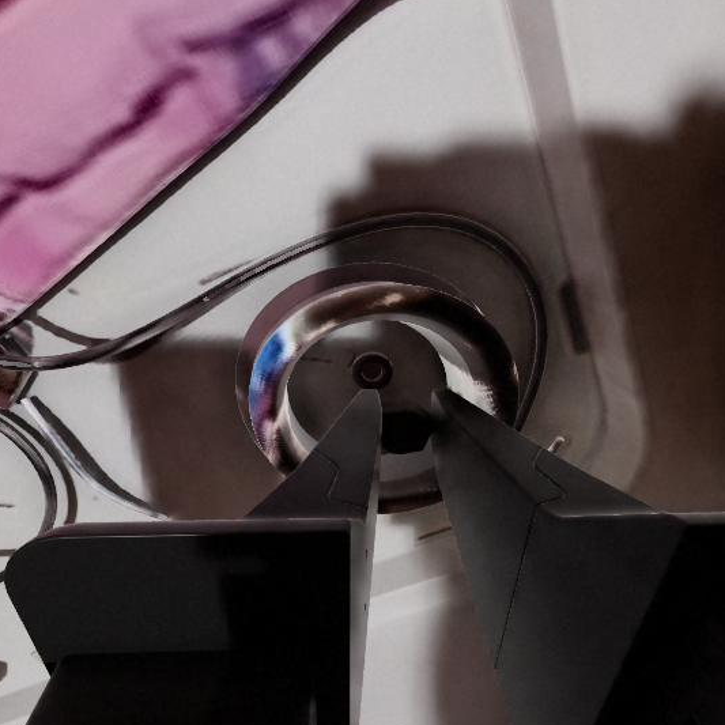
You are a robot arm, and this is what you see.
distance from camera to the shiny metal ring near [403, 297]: 9.6cm
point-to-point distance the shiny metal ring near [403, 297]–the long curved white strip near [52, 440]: 10.9cm
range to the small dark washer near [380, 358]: 12.9cm
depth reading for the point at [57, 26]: 8.3cm
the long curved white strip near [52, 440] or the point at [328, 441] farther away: The long curved white strip near [52, 440]
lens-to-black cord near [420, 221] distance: 11.3cm
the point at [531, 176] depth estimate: 11.4cm
